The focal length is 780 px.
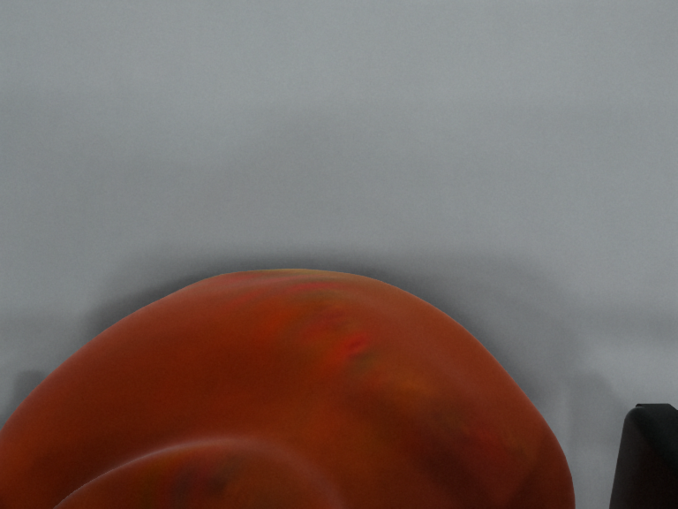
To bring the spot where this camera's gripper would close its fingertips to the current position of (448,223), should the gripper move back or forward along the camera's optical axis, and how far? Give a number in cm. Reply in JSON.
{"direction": "forward", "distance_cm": 4.6}

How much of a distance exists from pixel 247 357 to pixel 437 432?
0.087 feet

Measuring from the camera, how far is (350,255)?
15.6 centimetres

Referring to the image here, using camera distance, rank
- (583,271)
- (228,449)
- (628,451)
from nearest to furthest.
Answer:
1. (228,449)
2. (628,451)
3. (583,271)

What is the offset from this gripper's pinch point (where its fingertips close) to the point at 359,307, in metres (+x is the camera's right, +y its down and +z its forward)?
(0.013, -0.021, 0.001)

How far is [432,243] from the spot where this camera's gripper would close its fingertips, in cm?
6.2

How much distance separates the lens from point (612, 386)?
151 mm

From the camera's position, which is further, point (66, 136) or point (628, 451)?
point (66, 136)

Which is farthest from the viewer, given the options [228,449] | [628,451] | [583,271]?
[583,271]

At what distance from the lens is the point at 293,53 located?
0.539 ft

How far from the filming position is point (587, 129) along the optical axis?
16.1cm

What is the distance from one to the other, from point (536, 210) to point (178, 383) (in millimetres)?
88

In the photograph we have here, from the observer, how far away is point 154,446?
0.09 m

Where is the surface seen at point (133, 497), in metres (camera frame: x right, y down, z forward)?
(-0.020, 0.023, 0.075)

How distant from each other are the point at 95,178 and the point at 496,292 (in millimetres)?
84

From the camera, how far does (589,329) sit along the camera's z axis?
153 mm

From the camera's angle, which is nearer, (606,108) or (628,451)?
(628,451)

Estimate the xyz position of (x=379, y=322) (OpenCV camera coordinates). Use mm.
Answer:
(6, 10, 111)

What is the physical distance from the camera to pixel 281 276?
0.417ft

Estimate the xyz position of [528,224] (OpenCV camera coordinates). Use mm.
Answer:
(38, -6, 157)

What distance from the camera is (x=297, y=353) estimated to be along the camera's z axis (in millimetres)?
100

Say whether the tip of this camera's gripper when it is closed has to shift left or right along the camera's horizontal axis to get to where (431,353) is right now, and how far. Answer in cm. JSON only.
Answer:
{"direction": "right", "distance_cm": 2.4}

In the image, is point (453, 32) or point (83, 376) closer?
point (83, 376)

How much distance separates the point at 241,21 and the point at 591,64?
7.4 centimetres

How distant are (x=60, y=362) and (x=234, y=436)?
0.259 feet

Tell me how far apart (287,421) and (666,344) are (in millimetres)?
93

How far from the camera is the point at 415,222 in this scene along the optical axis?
0.16 metres
